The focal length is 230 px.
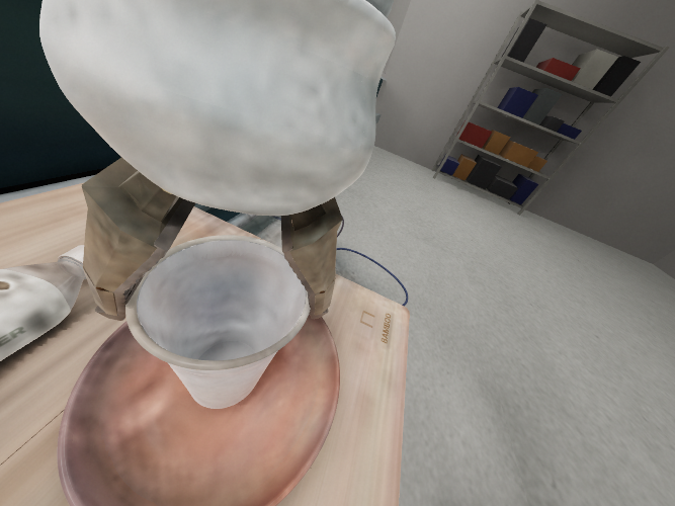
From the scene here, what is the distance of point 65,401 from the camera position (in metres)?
0.215

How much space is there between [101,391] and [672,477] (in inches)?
64.93

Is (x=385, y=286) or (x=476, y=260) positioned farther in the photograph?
(x=476, y=260)

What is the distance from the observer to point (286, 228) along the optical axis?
4.86 inches

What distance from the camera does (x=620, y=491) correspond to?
0.737 meters

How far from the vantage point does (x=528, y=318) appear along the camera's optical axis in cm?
127.2

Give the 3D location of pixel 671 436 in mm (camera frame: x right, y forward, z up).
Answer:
(1389, 952, -749)

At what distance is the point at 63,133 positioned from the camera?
0.423 m

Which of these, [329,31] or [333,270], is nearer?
[329,31]

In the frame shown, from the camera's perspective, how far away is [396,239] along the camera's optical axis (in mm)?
1483

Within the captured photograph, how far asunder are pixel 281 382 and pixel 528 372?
1187mm

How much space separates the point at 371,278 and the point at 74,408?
1.017m

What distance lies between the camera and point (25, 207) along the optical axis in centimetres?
34.0

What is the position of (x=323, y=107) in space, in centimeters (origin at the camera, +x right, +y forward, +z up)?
(-0.3, 6.0, 3.9)

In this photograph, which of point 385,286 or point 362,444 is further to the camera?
point 385,286

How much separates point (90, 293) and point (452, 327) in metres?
1.149

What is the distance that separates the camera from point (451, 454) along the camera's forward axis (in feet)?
2.226
